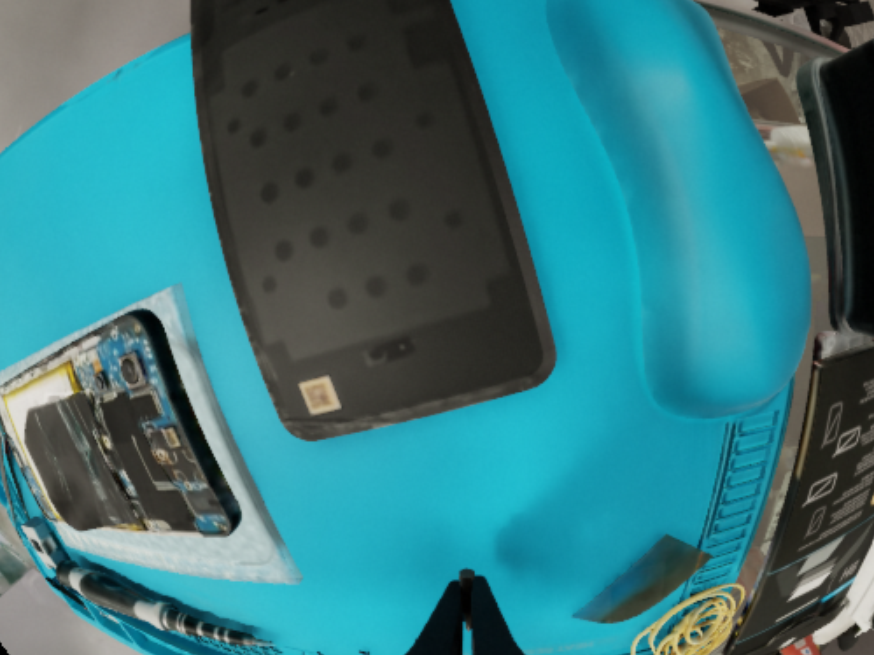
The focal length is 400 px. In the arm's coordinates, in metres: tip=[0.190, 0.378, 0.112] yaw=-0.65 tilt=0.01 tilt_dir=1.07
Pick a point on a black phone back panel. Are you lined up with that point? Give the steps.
Black phone back panel: at (310, 95)
Spot straight below the gripper: (468, 549)
Offset right in the picture ≈ -0.040 m
Offset up in the picture ≈ 0.130 m
Picture right, in the arm's axes = (cos(yaw), sin(yaw)) = (cos(-0.65), sin(-0.65)) = (0.796, -0.605)
Picture up, in the arm's axes = (-sin(yaw), cos(yaw)) = (0.605, 0.796)
Move = offset right × picture right + offset up × picture up = -0.040 × (0.796, -0.605) + 0.130 × (0.605, 0.796) = (0.047, 0.128) m
Target = tip + move = (0.190, 0.378) + (0.047, 0.128) = (0.237, 0.506) m
Distance to move = √(0.047² + 0.128²) = 0.136 m
Lined up (within 0.02 m)? 0.136 ≥ 0.02, so no
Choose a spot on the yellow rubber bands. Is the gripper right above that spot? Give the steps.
Yellow rubber bands: at (671, 640)
Spot straight below the gripper: (468, 549)
Offset right in the picture ≈ 0.081 m
Offset up in the picture ≈ -0.059 m
Picture right, in the arm's axes = (cos(yaw), sin(yaw)) = (cos(-0.65), sin(-0.65)) = (0.796, -0.605)
Picture up, in the arm's axes = (-sin(yaw), cos(yaw)) = (0.605, 0.796)
Move = offset right × picture right + offset up × picture up = 0.081 × (0.796, -0.605) + (-0.059) × (0.605, 0.796) = (0.029, -0.096) m
Target = tip + move = (0.190, 0.378) + (0.029, -0.096) = (0.219, 0.282) m
Distance to move = √(0.029² + (-0.096)²) = 0.100 m
Lined up (within 0.02 m)? 0.100 ≥ 0.02, so no
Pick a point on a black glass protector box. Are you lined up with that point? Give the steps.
Black glass protector box: at (841, 505)
Spot straight below the gripper: (468, 549)
Offset right in the picture ≈ 0.153 m
Offset up in the picture ≈ -0.005 m (measured parallel to the ground, though from here the point appears above the landing spot)
Picture right, in the arm's axes = (cos(yaw), sin(yaw)) = (cos(-0.65), sin(-0.65)) = (0.796, -0.605)
Picture up, in the arm's axes = (-sin(yaw), cos(yaw)) = (0.605, 0.796)
Move = offset right × picture right + offset up × picture up = 0.153 × (0.796, -0.605) + (-0.005) × (0.605, 0.796) = (0.119, -0.097) m
Target = tip + move = (0.190, 0.378) + (0.119, -0.097) = (0.309, 0.281) m
Distance to move = √(0.119² + (-0.097)²) = 0.154 m
Lined up (within 0.02 m)? 0.154 ≥ 0.02, so no
